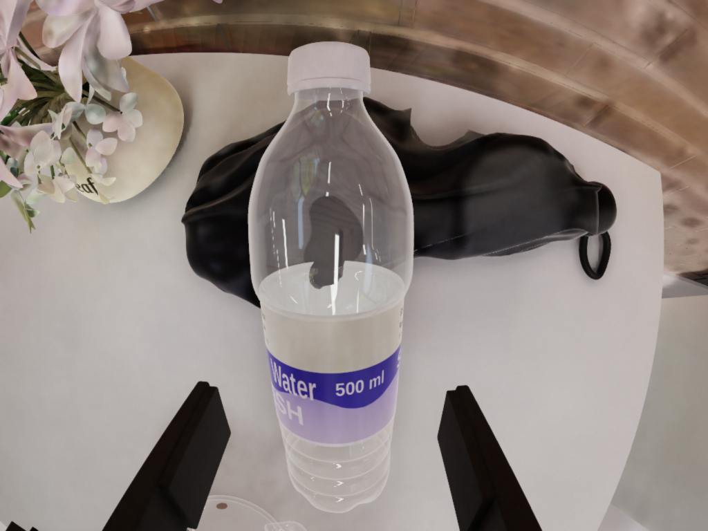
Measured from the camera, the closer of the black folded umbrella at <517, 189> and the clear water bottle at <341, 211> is the clear water bottle.
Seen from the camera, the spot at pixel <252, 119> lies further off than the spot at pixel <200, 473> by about 16.1cm.
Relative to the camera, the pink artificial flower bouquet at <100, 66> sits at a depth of 9.8cm.
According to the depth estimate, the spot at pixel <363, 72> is 10.8cm from the camera.
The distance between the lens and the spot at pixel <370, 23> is 22.8cm.
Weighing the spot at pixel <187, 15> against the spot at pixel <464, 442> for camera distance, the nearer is the spot at pixel <464, 442>.
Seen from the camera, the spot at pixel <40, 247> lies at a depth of 22.5cm.
